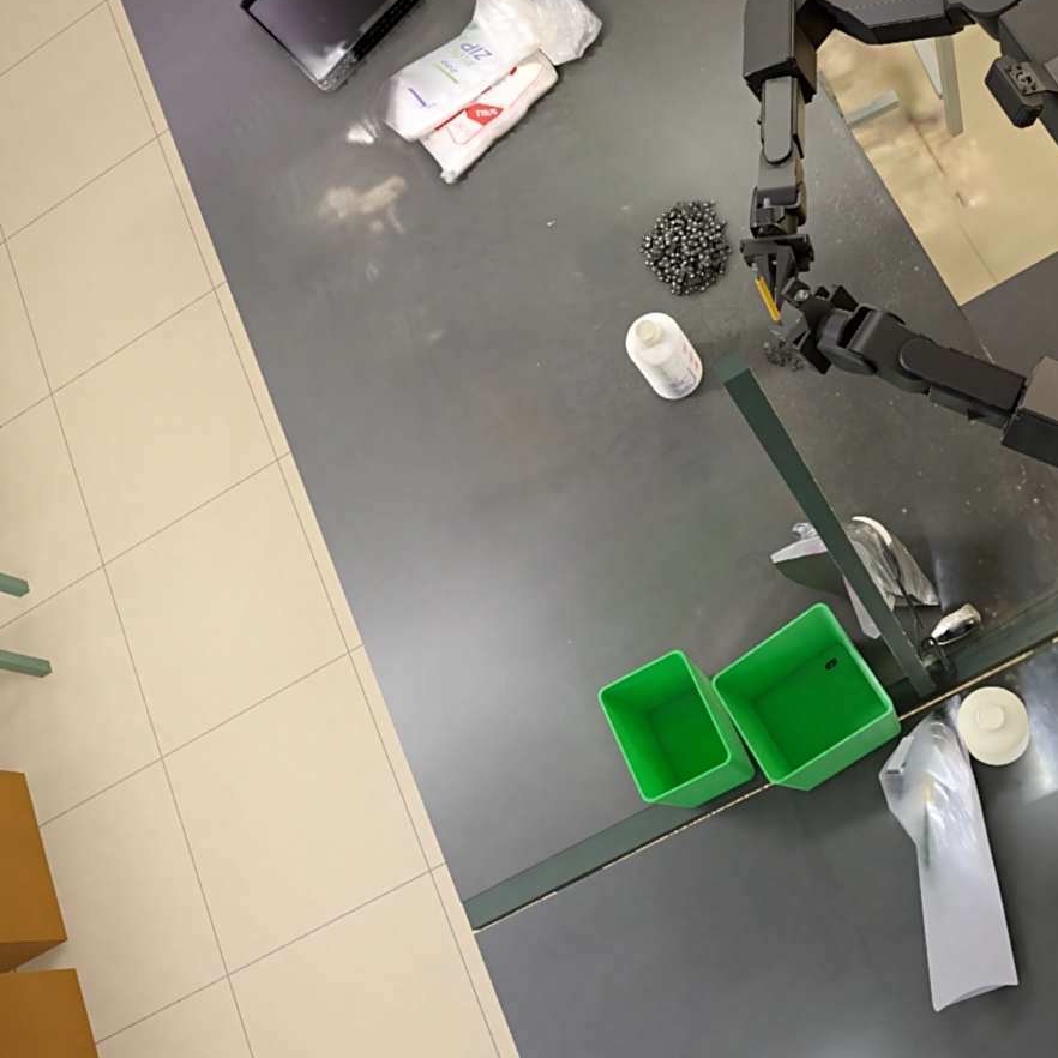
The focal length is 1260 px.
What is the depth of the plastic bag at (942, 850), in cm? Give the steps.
Actual size ≈ 39.4 cm
Edges: (917, 725), (972, 996)
Apparent size = √((972 - 917)² + (996 - 725)²) = 277 px
Depth = focal length × actual size / apparent size = 1260 × 39.4 / 277 = 179.2 cm
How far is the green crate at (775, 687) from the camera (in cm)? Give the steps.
Actual size ≈ 22.4 cm
Edges: (746, 743), (866, 663)
Apparent size = √((866 - 746)² + (743 - 663)²) = 144 px
Depth = focal length × actual size / apparent size = 1260 × 22.4 / 144 = 196.0 cm
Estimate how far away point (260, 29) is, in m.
2.688
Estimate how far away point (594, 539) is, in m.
2.197
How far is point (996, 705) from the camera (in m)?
1.730
